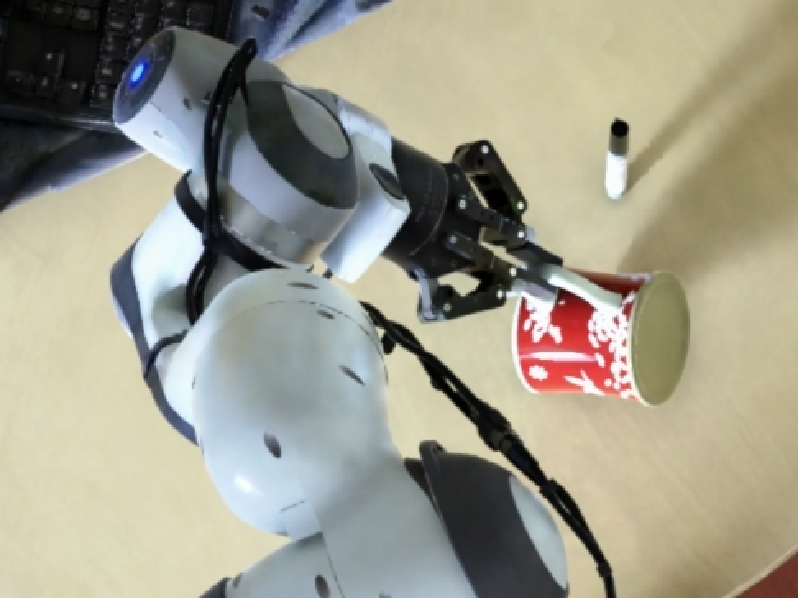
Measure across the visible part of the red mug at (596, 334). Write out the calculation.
Actual span ≈ 12.8 cm
Opposite edges: (514, 329), (689, 341)
Span in the image = √((689 - 514)² + (341 - 329)²) = 175 px
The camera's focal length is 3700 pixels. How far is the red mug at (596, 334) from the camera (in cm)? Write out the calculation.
Distance = focal length × actual span / span in the image = 3700 × 12.8 / 175 = 270.6 cm
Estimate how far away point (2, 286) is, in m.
2.660
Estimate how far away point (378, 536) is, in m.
1.963
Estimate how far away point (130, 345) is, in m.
2.648
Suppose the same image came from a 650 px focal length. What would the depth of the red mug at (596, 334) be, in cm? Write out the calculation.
Distance = focal length × actual span / span in the image = 650 × 12.8 / 175 = 47.5 cm
